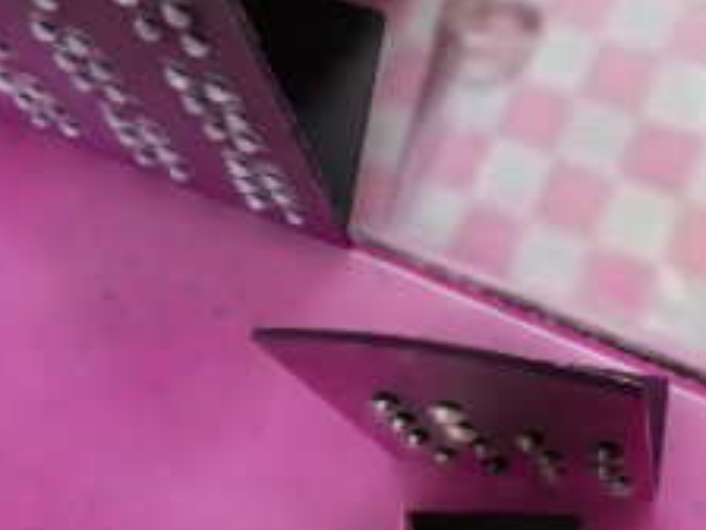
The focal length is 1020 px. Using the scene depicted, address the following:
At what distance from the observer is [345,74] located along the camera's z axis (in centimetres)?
23.4

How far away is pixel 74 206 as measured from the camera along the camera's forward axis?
0.25m

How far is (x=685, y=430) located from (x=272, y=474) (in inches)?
3.48

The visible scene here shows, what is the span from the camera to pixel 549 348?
0.21 m

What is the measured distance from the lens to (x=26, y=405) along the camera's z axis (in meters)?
0.25

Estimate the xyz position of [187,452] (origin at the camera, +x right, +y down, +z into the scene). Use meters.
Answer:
(-0.036, 0.041, 0.233)

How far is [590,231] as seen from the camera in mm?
212

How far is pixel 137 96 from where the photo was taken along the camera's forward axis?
7.88 inches

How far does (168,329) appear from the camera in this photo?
0.24 metres

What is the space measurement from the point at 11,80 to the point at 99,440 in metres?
0.08

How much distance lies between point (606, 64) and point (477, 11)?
0.108 ft

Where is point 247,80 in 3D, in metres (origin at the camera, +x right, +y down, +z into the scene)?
(-0.017, -0.030, 0.168)

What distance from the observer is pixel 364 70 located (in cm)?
23.2

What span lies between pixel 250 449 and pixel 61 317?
0.06 m

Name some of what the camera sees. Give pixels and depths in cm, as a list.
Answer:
- stud display stand (474,421): 16.3 cm
